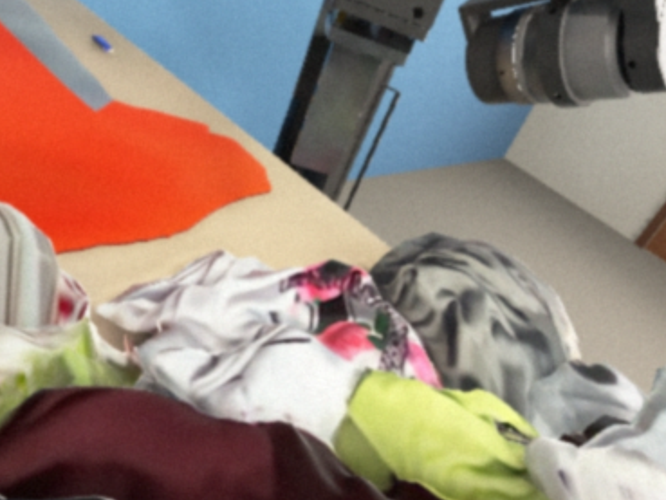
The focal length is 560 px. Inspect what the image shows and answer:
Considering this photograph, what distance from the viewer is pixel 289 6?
64.98 inches

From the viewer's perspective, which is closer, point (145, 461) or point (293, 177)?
point (145, 461)

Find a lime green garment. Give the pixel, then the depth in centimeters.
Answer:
[390, 439], 26.5 centimeters

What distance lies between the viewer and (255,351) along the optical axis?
0.27 meters

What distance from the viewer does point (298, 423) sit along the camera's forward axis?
0.25 meters

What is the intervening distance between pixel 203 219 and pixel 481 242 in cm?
22.4

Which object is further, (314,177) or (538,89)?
(314,177)

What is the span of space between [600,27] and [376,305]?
0.22m

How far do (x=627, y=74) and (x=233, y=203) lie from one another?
12.82 inches

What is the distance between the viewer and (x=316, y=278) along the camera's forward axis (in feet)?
1.18

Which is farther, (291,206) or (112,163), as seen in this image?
(291,206)

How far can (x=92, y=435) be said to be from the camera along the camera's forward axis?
19.1 cm

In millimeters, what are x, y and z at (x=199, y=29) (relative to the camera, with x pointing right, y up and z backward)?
(-350, 579, -1487)

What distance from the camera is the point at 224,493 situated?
0.20 metres

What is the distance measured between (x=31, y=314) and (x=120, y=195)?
21.8cm

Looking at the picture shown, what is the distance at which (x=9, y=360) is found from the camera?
207 millimetres

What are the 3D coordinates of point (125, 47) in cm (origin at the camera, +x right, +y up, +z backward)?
(-25.9, 25.3, -71.2)

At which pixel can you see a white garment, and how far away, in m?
(224, 338), 0.308 m

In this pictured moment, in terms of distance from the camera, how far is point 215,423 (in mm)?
221
